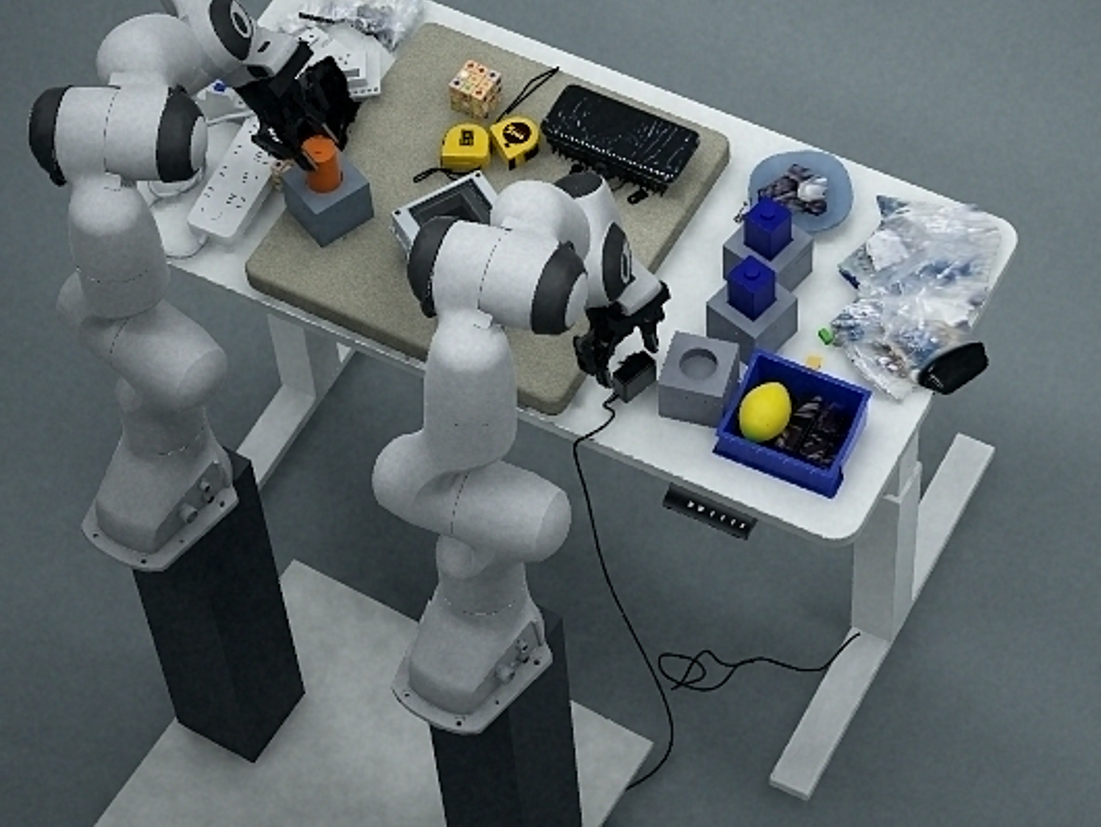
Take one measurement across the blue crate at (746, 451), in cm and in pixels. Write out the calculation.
True size ≈ 17.7 cm
Opposite edges: (733, 399), (854, 446)
Apparent size = √((854 - 733)² + (446 - 399)²) = 130 px
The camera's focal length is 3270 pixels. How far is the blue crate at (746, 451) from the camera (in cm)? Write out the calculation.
Distance = focal length × true size / apparent size = 3270 × 17.7 / 130 = 445.2 cm
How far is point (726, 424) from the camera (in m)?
4.448
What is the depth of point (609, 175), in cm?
467.4
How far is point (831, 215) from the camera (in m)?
4.688
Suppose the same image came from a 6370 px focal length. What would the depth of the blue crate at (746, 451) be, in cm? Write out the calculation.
Distance = focal length × true size / apparent size = 6370 × 17.7 / 130 = 867.3 cm
